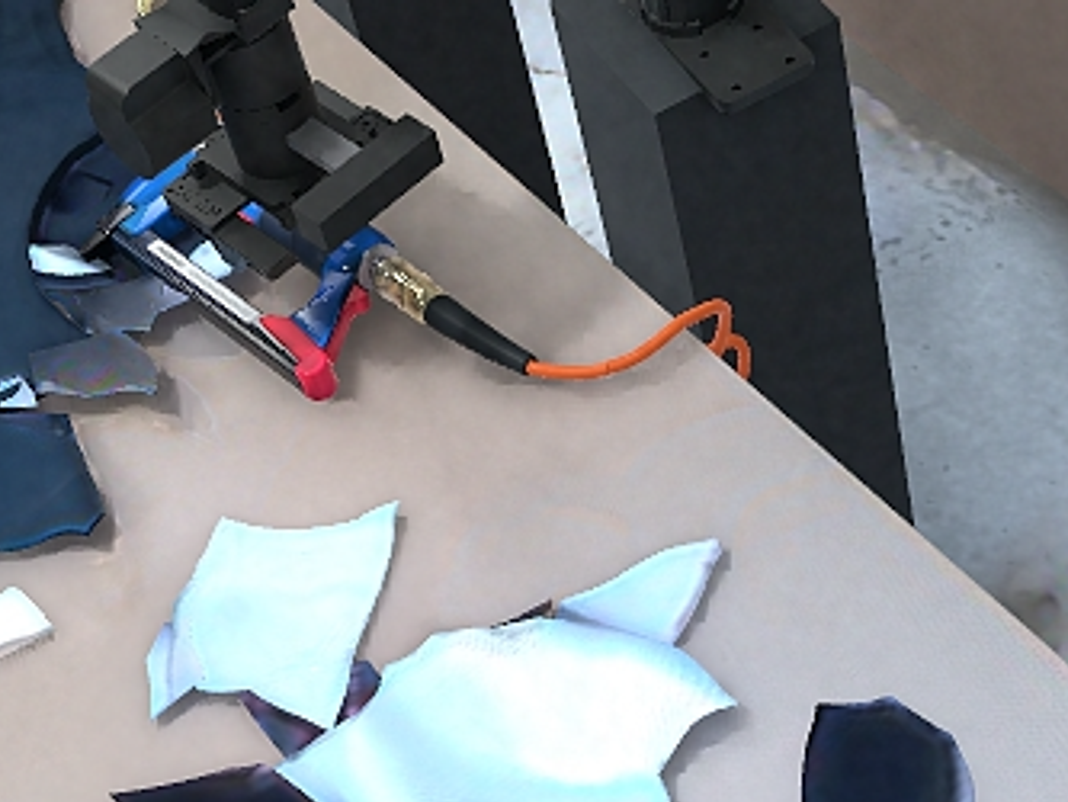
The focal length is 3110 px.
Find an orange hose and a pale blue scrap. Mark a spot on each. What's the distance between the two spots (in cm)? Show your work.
Orange hose: pixel (723, 309), depth: about 186.7 cm
Pale blue scrap: pixel (245, 623), depth: about 174.6 cm
Gap in the image plane: about 32.7 cm
Depth gap = 186.7 - 174.6 = 12.1 cm
Total distance = sqrt(gap in the image plane^2 + depth gap^2) = sqrt(32.7^2 + 12.1^2) = 34.9 cm
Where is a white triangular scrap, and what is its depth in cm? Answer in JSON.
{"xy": [17, 614], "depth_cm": 178.3}
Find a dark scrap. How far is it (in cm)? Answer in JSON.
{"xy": [896, 774], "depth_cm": 161.9}
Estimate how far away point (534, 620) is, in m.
1.707
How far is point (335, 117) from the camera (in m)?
1.839
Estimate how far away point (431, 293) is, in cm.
186.3
